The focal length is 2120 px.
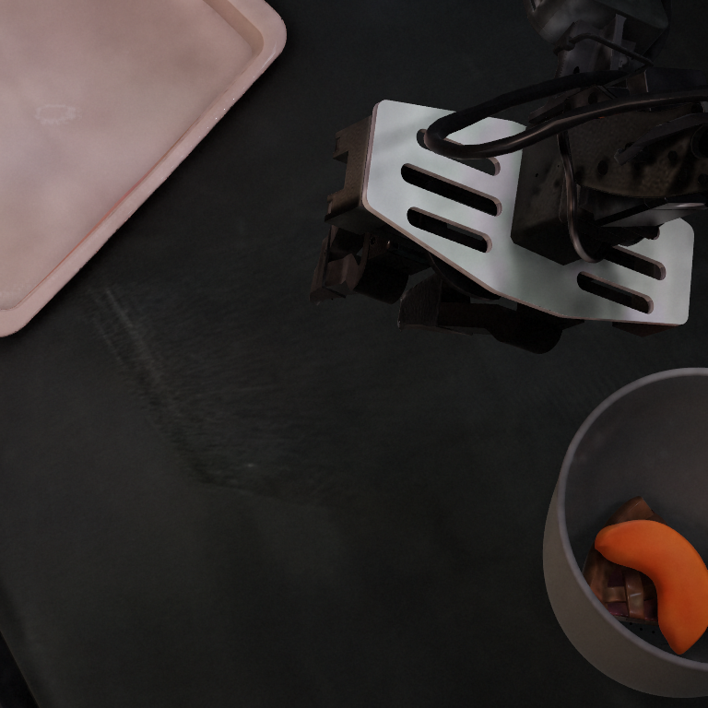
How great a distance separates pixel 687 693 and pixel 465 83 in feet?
1.063

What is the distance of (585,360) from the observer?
96.8 cm

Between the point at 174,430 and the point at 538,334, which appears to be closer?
the point at 538,334

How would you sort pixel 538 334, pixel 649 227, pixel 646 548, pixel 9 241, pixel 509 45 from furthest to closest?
pixel 509 45, pixel 9 241, pixel 646 548, pixel 538 334, pixel 649 227

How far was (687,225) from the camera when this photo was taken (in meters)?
0.811

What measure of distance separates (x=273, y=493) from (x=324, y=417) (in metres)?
0.043

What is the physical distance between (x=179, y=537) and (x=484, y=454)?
14.1 centimetres

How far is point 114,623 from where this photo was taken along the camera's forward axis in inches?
35.43

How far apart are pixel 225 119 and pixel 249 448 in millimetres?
164

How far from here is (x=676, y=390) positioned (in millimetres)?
860

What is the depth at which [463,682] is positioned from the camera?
0.905 meters

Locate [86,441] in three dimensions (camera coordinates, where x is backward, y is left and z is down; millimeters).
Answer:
(-930, 117, 38)

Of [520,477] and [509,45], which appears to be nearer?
[520,477]

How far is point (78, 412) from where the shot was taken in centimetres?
93.5

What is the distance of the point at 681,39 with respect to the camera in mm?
1039

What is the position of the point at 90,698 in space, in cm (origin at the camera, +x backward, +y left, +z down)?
(-88.7, 11.0, 14.4)

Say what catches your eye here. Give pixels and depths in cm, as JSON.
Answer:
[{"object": "orange fruit slice", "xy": [684, 576], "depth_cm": 88.9}]

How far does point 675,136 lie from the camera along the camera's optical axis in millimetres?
669
